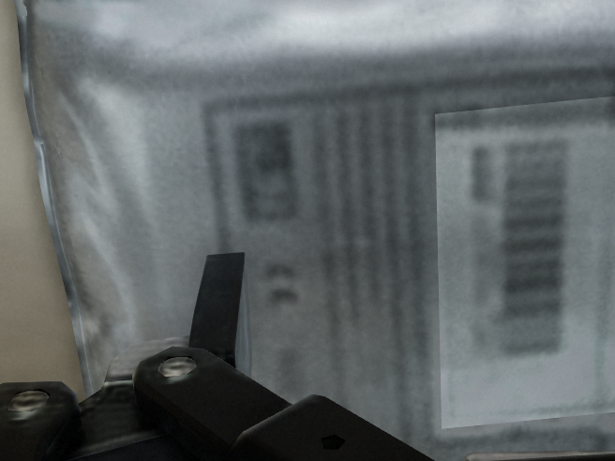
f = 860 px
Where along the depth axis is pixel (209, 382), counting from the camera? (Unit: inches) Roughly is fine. 4
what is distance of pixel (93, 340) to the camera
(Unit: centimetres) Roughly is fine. 19
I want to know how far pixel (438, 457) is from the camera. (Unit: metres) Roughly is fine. 0.20
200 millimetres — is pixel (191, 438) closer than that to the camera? Yep
